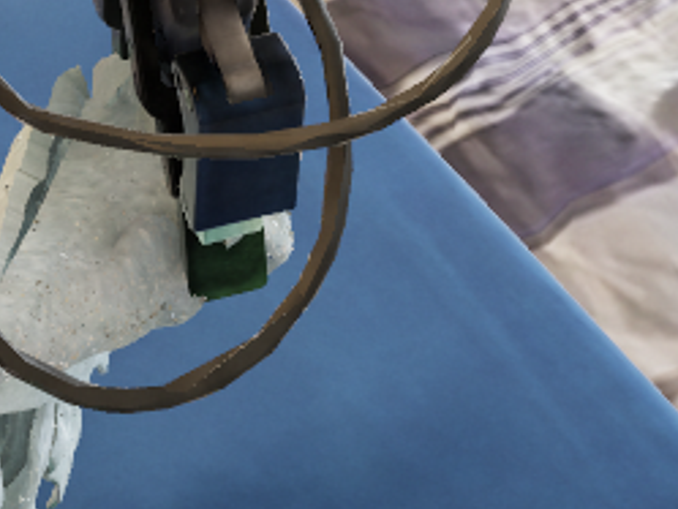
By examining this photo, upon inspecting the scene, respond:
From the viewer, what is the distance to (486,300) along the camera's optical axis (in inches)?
44.92

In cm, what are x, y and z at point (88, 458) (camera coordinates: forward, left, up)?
(109.7, 7.5, -6.1)

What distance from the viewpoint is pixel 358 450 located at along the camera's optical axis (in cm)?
109.3

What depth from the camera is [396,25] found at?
4.933ft

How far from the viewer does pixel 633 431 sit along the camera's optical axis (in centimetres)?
109.5

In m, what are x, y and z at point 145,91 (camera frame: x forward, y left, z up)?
(0.921, 0.048, 0.041)

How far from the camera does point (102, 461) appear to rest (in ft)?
3.595

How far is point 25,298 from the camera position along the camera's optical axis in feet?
3.109

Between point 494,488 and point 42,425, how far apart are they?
0.508 feet

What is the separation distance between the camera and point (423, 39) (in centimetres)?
149.6

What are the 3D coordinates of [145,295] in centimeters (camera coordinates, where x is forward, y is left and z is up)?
(95.9, 5.0, -1.1)

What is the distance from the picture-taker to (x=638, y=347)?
1.406m

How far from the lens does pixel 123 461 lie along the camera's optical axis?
43.12 inches
